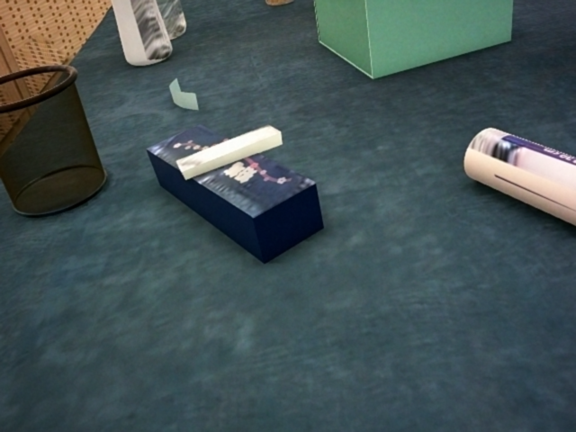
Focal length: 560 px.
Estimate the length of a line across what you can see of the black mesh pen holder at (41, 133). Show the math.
Physical size ≈ 12.8 cm
Opposite edges: (22, 70), (64, 212)
Size in pixels = sqrt((64 - 22)^2 + (212 - 70)^2) = 148 px
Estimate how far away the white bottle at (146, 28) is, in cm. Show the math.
Physical size ≈ 6.0 cm
Opposite edges: (119, 35), (163, 24)
Size in pixels = sqrt((163 - 119)^2 + (35 - 24)^2) = 45 px
Depth = focal length * physical size / size in pixels = 560 * 6.0 / 45 = 74.7 cm
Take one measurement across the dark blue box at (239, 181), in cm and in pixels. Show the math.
Physical size ≈ 6.1 cm
Opposite edges: (209, 222), (260, 154)
Size in pixels = sqrt((260 - 209)^2 + (222 - 154)^2) = 85 px
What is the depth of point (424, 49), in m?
0.59
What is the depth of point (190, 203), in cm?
42.9
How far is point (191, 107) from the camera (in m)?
0.61
